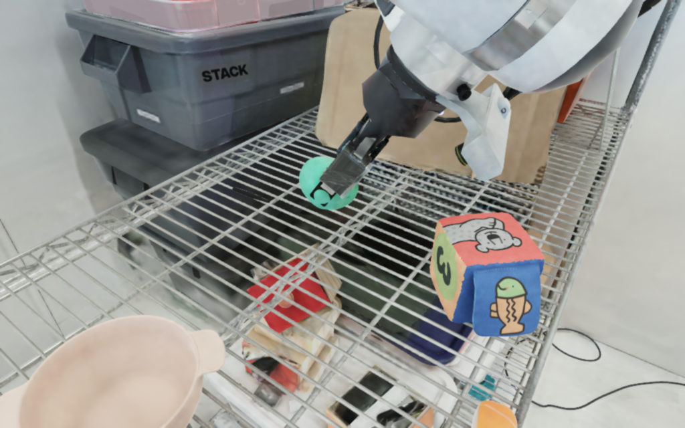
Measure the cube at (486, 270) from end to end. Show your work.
Physical size ≈ 12.3 cm
Endpoints: (486, 212), (486, 336)
Size in the image = 336 − 212 = 124 px
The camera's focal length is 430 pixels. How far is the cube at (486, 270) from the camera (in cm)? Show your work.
Distance from the camera = focal length × physical size / size in the image = 430 × 12.3 / 124 = 42.7 cm
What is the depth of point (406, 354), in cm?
88.9
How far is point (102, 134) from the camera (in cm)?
105.6
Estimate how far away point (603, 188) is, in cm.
63.6
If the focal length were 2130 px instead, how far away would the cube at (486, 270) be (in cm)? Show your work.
Distance from the camera = focal length × physical size / size in the image = 2130 × 12.3 / 124 = 211.3 cm
